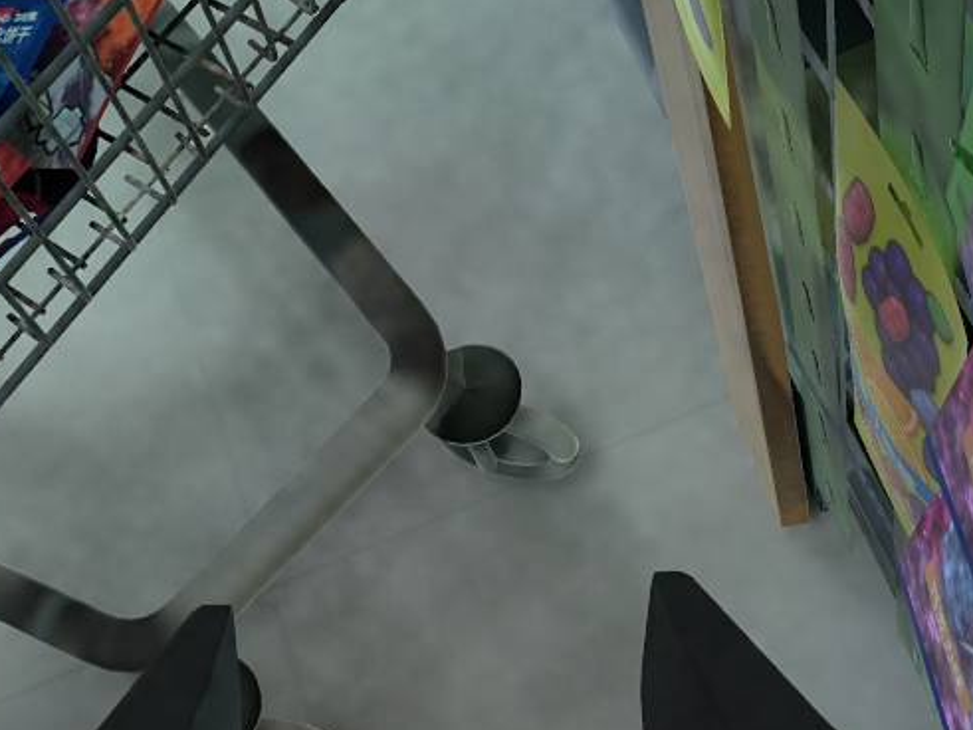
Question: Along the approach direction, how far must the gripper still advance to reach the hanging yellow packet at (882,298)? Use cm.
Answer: 36.0

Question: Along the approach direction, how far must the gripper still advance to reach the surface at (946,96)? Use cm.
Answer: 28.7

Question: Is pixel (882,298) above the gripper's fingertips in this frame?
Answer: yes

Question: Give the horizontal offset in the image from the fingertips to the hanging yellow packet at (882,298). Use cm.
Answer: right 14.4

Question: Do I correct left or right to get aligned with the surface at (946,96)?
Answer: right

